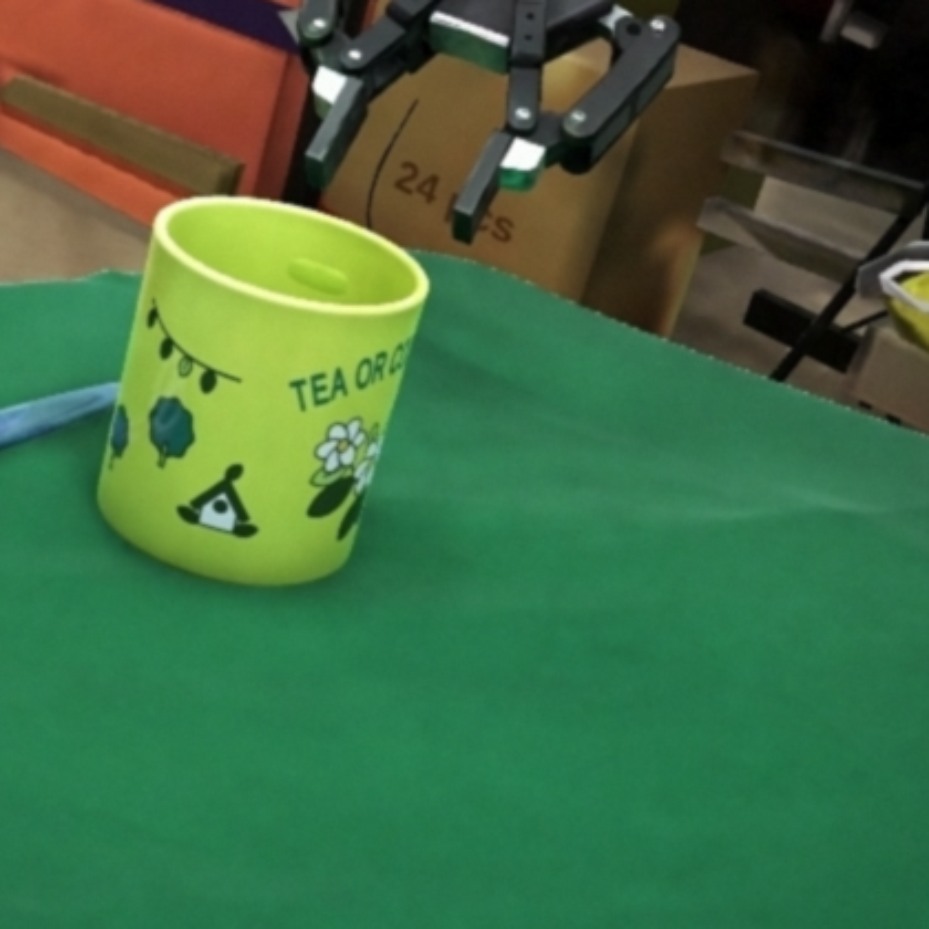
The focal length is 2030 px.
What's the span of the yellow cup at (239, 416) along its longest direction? Roughly 12.5 centimetres.
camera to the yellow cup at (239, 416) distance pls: Roughly 59.2 centimetres.
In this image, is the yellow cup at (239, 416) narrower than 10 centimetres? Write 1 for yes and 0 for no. 1
